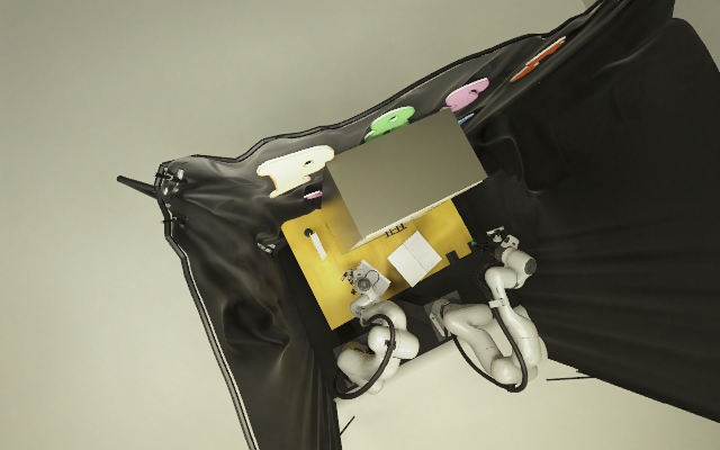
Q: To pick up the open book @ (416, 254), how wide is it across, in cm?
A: Roughly 29.9 cm.
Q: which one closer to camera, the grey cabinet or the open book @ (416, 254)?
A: Closer: the grey cabinet
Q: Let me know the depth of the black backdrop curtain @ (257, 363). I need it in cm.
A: Maybe 95.5 cm.
